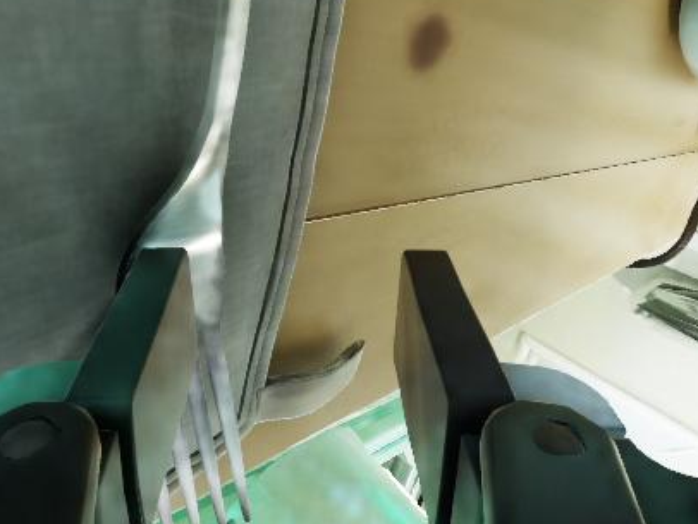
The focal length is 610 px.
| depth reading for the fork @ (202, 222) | 10 cm |
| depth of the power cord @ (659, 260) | 49 cm |
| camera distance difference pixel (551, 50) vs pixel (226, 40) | 13 cm |
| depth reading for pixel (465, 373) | 7 cm |
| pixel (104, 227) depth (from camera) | 9 cm |
